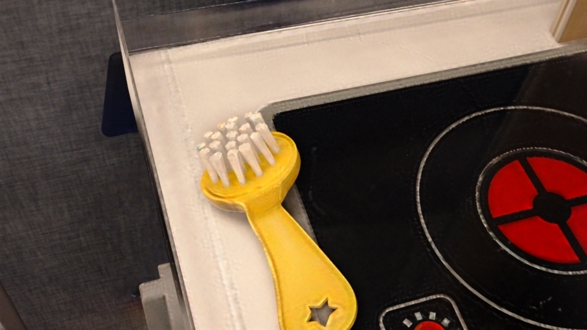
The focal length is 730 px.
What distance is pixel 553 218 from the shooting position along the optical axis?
0.947ft

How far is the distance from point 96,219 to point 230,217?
30.9cm

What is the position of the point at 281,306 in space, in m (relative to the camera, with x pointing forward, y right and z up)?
(0.261, -0.004, -0.051)

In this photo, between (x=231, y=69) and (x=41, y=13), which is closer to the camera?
(x=231, y=69)

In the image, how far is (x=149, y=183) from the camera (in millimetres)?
551

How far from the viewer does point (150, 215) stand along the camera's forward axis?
1.915 feet

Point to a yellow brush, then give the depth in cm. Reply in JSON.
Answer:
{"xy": [299, 272], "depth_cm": 26.6}

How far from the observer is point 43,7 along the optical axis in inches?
15.74

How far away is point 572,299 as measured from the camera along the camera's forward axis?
267mm

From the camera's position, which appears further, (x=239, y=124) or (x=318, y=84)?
(x=318, y=84)

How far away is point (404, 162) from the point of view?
0.302m

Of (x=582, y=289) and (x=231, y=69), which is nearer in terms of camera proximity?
(x=582, y=289)

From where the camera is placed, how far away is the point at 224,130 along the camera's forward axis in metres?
0.292

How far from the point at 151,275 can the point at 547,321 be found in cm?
45.4

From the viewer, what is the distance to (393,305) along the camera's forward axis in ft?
0.858

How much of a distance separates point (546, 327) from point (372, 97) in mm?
122

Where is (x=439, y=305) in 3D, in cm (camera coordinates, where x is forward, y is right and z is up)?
(26.3, 5.3, -5.1)

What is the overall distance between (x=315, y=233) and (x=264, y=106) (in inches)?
2.69
